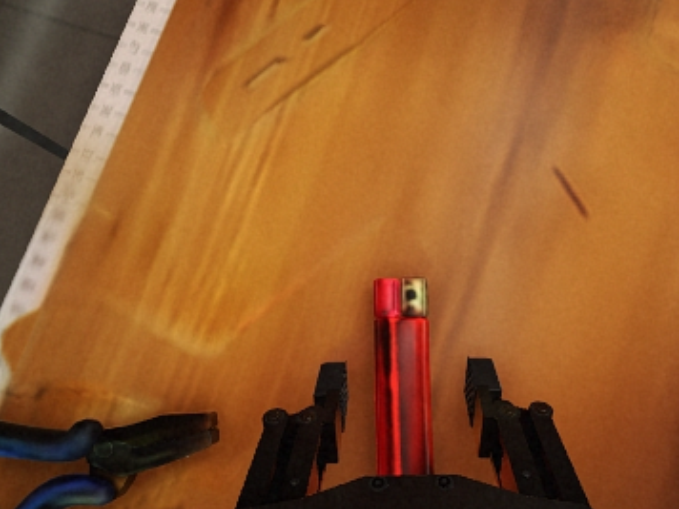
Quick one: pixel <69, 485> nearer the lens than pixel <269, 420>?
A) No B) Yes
A
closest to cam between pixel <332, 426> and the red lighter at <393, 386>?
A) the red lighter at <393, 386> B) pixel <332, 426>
B
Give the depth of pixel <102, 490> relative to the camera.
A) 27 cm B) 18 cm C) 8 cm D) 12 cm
B
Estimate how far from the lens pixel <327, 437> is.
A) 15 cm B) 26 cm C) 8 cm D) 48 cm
A
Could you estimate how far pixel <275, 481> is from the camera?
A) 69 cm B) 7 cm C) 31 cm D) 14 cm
D
